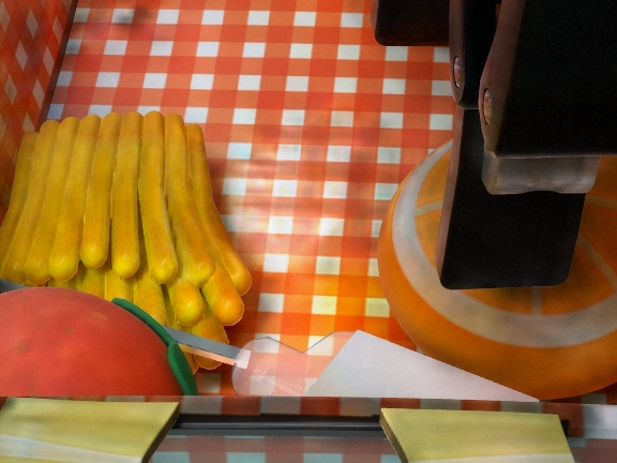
Please identify which of point (132, 355) and point (118, 86) is nearest the camera.
A) point (132, 355) B) point (118, 86)
Answer: A
How far from the camera would you say point (410, 254) is?
A) 22 cm B) 37 cm
Answer: B
depth of point (23, 72) relative to point (74, 353), how much more
A) 5 cm B) 10 cm C) 21 cm
Answer: B
Is point (604, 149) further back in the scene than point (84, 105)?
A) Yes B) No
Answer: B
Distance from point (84, 105) to point (410, 254)?
A) 11 cm B) 7 cm
Answer: A
Estimate, in the real 3D scene, the distance from point (604, 149) to point (23, 72).
A) 18 cm B) 10 cm C) 31 cm
Answer: A
Tell me how far it is between point (74, 353) and point (118, 86).
A) 28 cm B) 60 cm C) 13 cm
Answer: C
